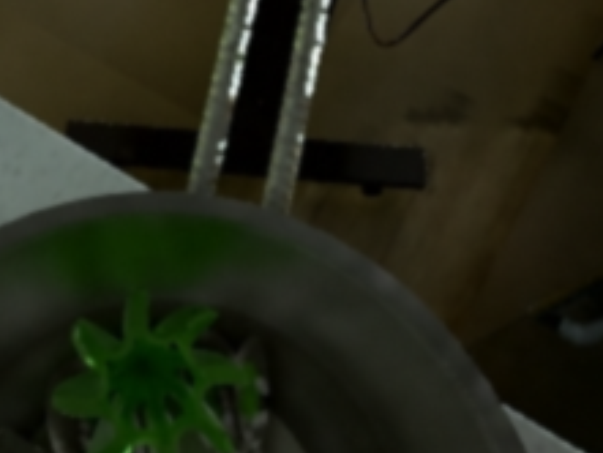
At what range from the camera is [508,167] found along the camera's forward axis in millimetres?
1384

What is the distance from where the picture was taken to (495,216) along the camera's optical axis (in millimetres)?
1345

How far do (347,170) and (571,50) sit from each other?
571 millimetres

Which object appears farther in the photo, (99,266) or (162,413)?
(162,413)

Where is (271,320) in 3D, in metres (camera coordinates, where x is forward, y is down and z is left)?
(0.251, 0.032, 0.012)

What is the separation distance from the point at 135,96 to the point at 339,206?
437mm

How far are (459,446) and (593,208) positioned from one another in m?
0.71

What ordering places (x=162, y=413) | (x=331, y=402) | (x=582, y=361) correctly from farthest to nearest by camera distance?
(x=582, y=361) → (x=331, y=402) → (x=162, y=413)

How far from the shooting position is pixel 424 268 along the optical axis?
50.75 inches

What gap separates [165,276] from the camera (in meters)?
0.23

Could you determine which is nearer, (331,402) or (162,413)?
(162,413)

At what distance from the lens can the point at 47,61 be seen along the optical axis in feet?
4.31

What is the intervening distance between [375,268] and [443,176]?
1.20 metres

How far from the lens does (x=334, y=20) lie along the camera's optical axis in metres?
1.44

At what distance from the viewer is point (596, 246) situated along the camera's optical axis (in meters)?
0.76

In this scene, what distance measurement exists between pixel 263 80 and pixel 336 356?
766 millimetres

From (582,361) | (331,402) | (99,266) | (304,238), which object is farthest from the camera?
(582,361)

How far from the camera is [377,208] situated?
131.5 centimetres

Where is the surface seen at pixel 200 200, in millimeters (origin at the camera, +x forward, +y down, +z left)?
(181, -7, 26)

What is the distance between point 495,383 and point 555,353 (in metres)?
0.13

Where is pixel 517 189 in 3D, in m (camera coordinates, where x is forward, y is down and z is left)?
(1.371, -0.072, -0.380)

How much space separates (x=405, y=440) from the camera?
0.748 feet

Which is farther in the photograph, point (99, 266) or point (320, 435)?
point (320, 435)
